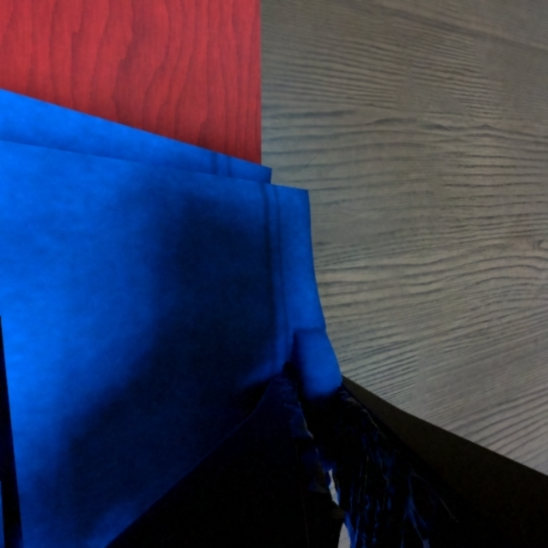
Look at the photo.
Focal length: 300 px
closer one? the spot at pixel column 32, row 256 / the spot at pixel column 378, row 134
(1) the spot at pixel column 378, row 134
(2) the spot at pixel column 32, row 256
2
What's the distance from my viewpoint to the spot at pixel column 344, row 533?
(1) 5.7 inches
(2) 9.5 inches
2
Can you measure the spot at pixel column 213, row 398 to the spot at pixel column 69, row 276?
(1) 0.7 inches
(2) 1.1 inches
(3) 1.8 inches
3
